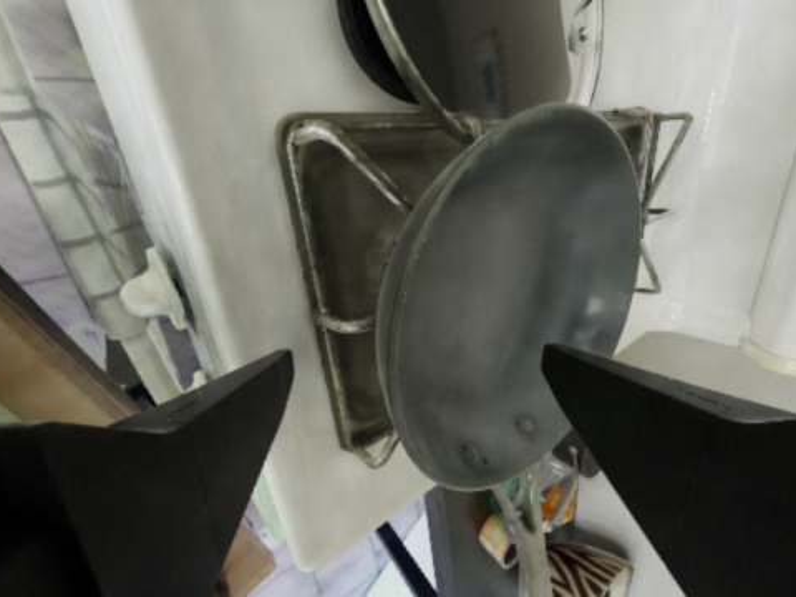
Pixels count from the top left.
In the left-right direction, the oven door handle at pixel (17, 78) is displaced from the claw by 23 centimetres left.
In the left-right direction, point (196, 266) is displaced from the claw by 10 centimetres left.
In the left-right direction, the stove knob at pixel (143, 300) is displaced from the claw by 15 centimetres left.
In the left-right direction, the grate at pixel (329, 131) is displaced from the claw by 4 centimetres left.
In the left-right direction, the stove grate at pixel (637, 110) is displaced from the claw by 22 centimetres right.
